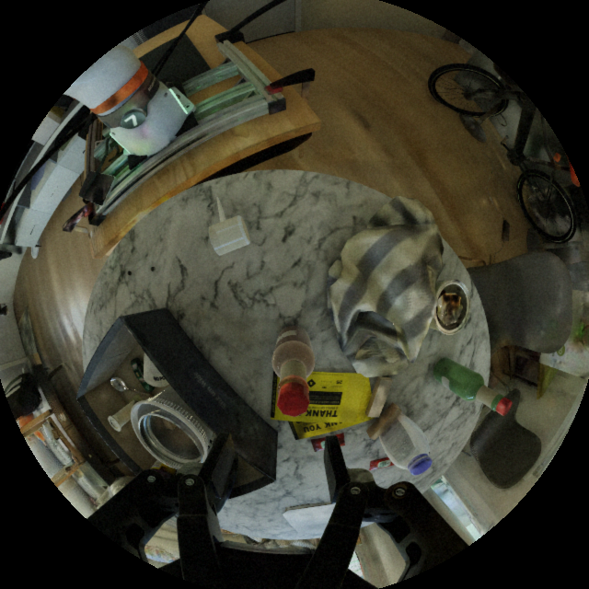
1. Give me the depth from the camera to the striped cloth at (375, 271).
The camera is 24.8 centimeters from the striped cloth at (375, 271).
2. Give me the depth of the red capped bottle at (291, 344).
The camera is 22.0 centimeters from the red capped bottle at (291, 344).
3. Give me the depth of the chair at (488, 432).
The camera is 65.8 centimeters from the chair at (488, 432).
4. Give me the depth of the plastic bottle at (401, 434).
The camera is 26.3 centimeters from the plastic bottle at (401, 434).
